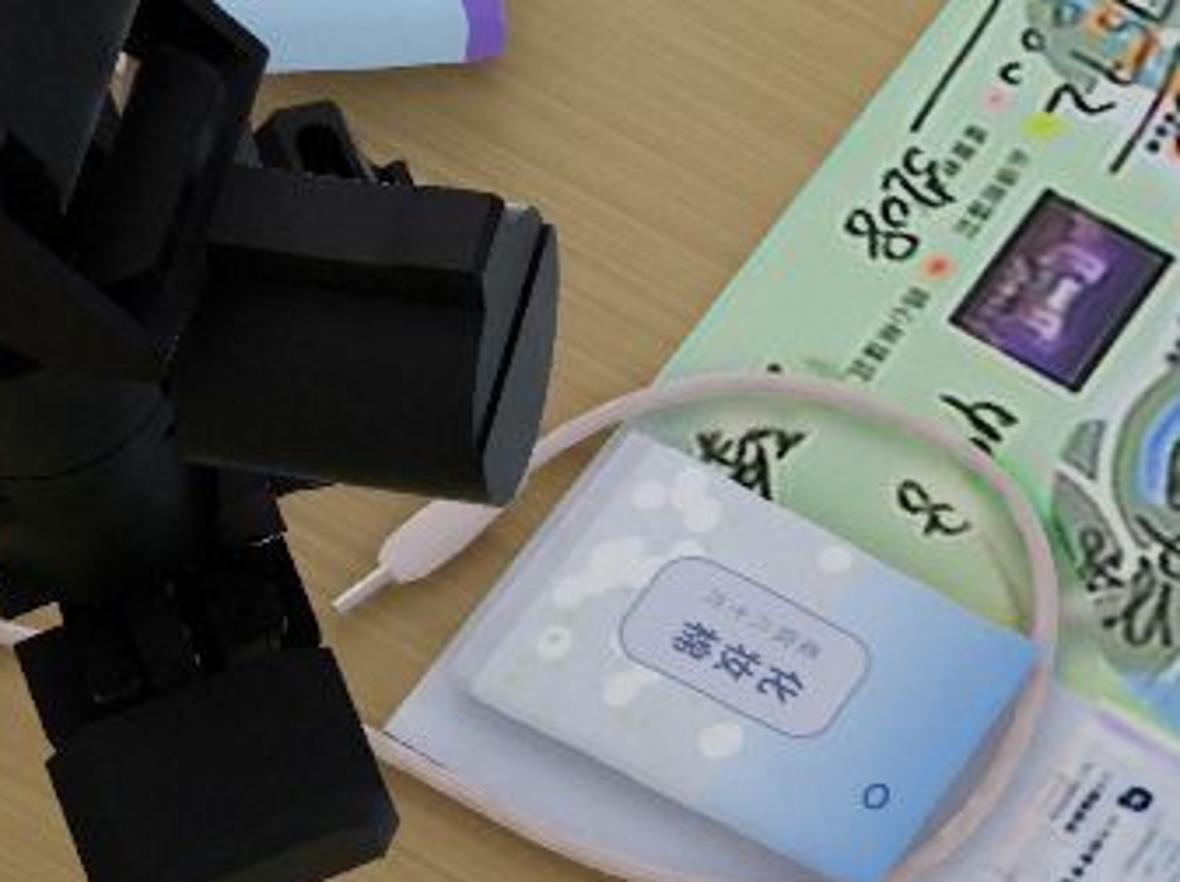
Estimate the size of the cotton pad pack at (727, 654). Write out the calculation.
True size ≈ 11.7 cm
Edges: (538, 553), (953, 776)
Size in pixels = √((953 − 538)² + (776 − 553)²) = 471 px
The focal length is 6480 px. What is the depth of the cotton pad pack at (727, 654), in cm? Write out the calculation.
Depth = focal length × true size ÷ size in pixels = 6480 × 11.7 ÷ 471 = 161.0 cm
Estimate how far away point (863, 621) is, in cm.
158.7
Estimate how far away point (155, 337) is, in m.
1.178
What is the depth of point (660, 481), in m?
1.610
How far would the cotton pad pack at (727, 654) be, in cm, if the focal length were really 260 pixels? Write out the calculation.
Depth = focal length × true size ÷ size in pixels = 260 × 11.7 ÷ 471 = 6.5 cm
